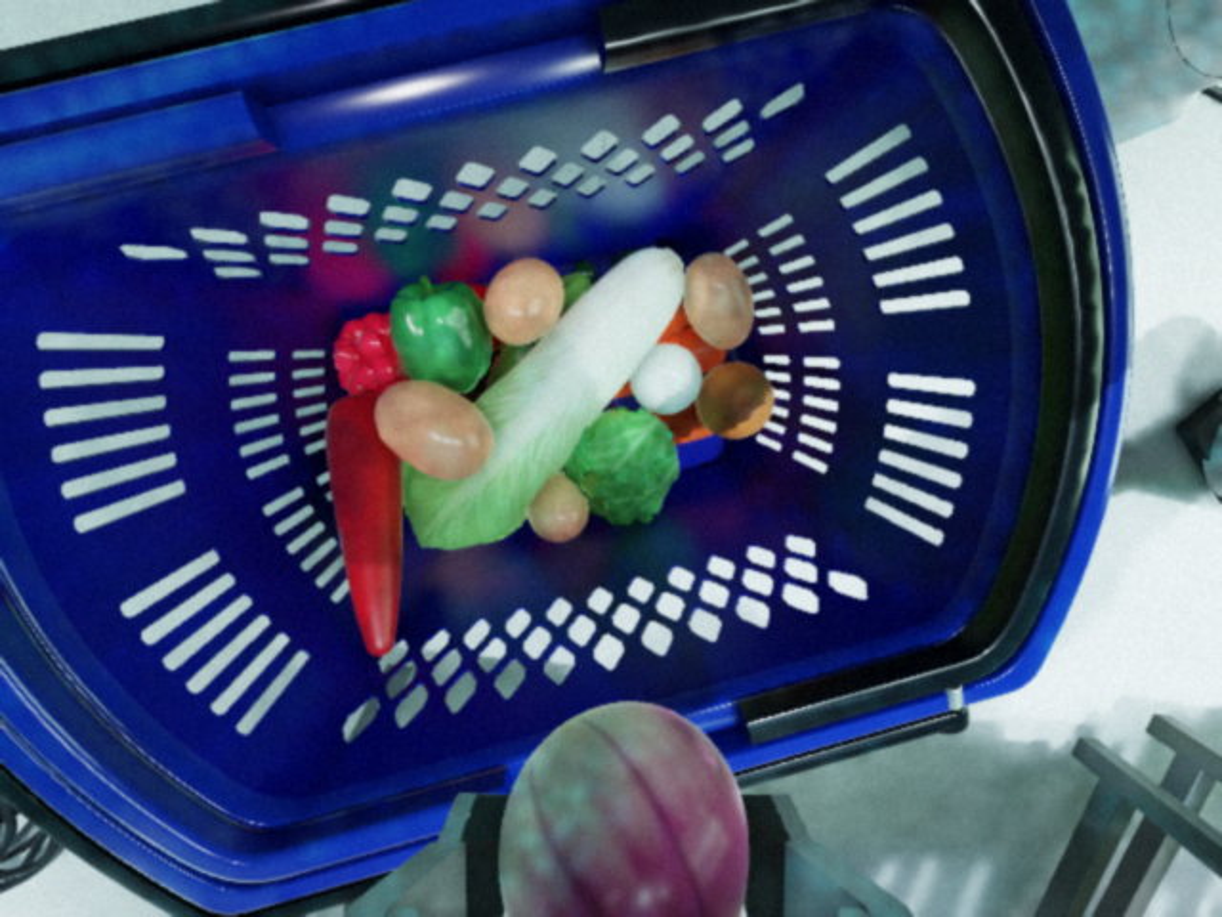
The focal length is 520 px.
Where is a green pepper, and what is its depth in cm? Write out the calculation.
Location: (422, 333)
Edge pixels: (389, 325), (492, 342)
Size in pixels = √((492 − 389)² + (342 − 325)²) = 104 px
True size ≈ 7.3 cm
Distance = focal length × true size / size in pixels = 520 × 7.3 / 104 = 36.5 cm
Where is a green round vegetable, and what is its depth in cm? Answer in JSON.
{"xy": [634, 467], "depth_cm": 39.7}
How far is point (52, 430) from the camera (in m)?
0.22
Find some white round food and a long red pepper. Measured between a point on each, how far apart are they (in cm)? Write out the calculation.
White round food: at (673, 390), depth ≈ 41.6 cm
Long red pepper: at (361, 539), depth ≈ 34.7 cm
Gap across the image ≈ 24.4 cm
Depth gap = 41.6 − 34.7 = 6.9 cm
Distance = √(gap across the image² + depth gap²) = √(24.4² + 6.9²) = 25.4 cm
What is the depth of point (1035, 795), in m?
0.73
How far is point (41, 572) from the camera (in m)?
0.21
